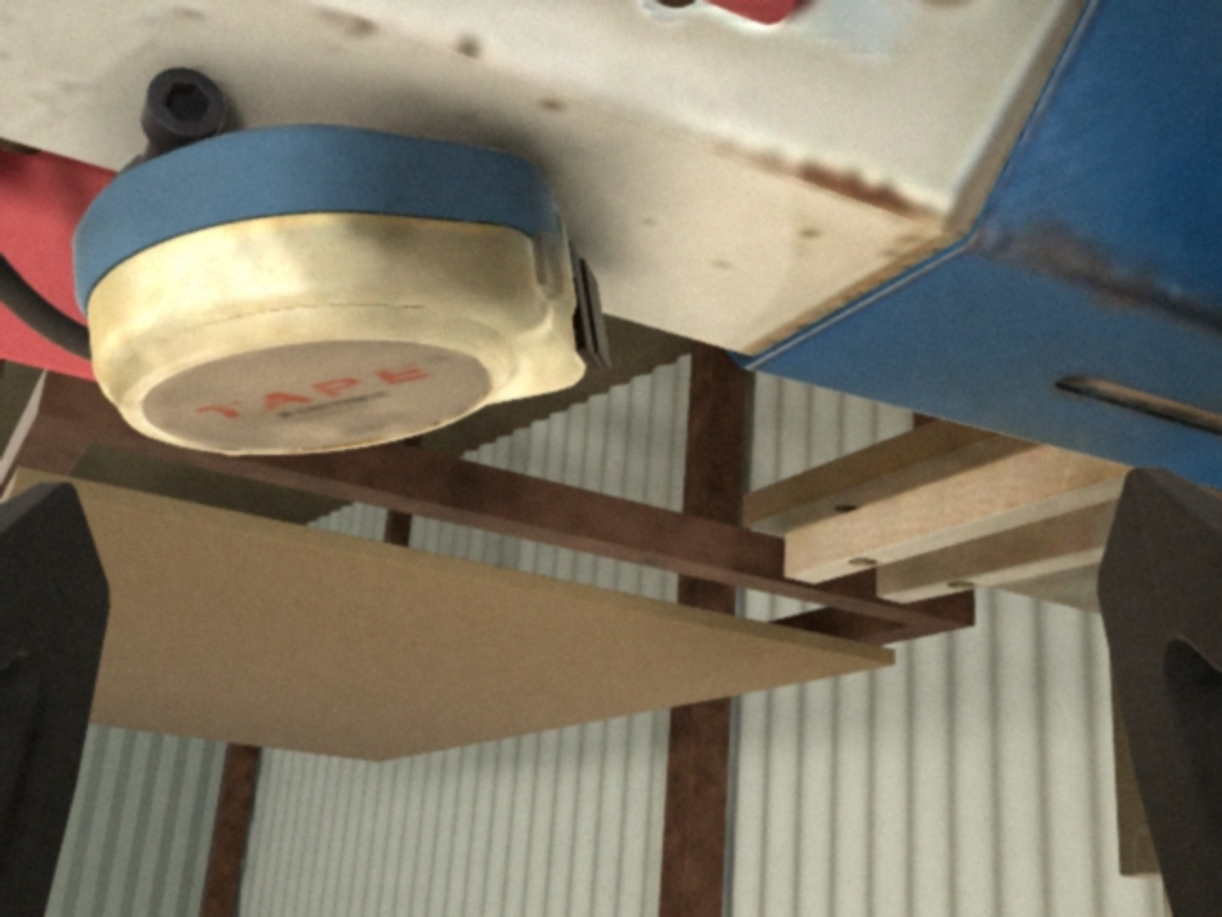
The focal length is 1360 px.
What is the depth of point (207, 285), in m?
0.164
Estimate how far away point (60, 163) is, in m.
0.226
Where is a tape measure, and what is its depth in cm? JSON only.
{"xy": [210, 300], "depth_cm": 16.4}
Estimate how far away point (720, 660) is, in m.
1.562
